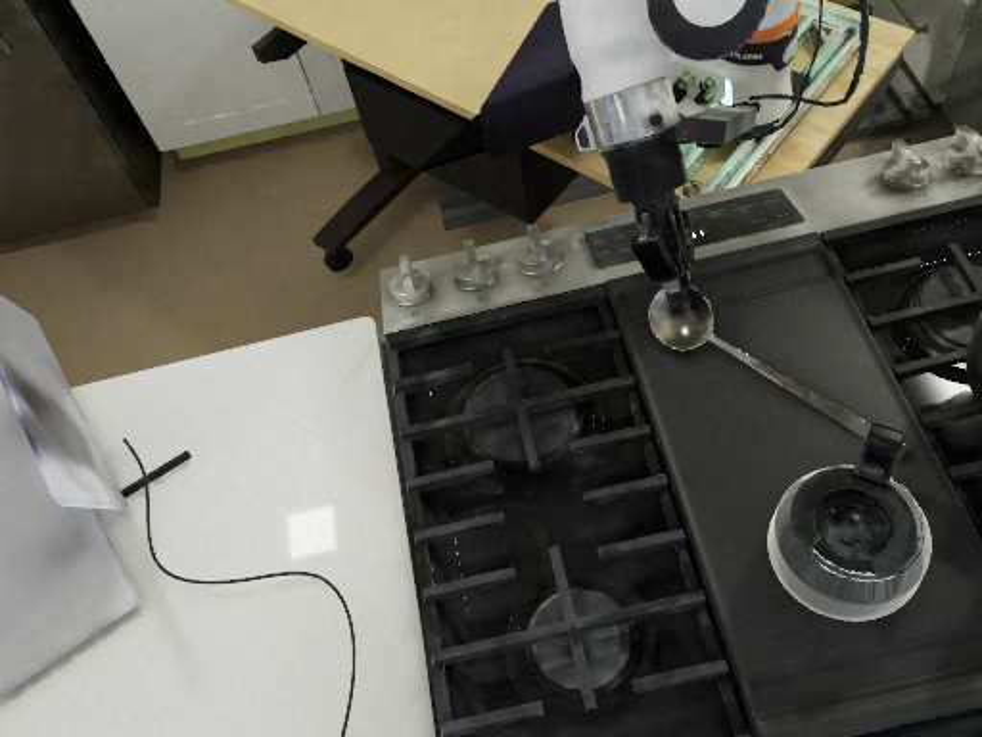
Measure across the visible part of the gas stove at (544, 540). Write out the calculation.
Actual size ≈ 24.8 cm
Opposite edges: (418, 570), (674, 510)
Size in the image = √((674 - 418)² + (570 - 510)²) = 263 px
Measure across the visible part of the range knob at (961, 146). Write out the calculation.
Actual size ≈ 5.7 cm
Opposite edges: (961, 126), (961, 174)
Size in the image = 174 - 126 = 48 px
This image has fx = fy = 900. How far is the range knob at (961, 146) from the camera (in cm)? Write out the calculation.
Depth = focal length · actual size / size in the image = 900 · 5.7 / 48 = 106.9 cm
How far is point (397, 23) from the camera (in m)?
1.648
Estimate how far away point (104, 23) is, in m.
2.157
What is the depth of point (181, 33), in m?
2.221
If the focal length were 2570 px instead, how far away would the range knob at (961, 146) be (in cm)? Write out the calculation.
Depth = focal length · actual size / size in the image = 2570 · 5.7 / 48 = 305.2 cm
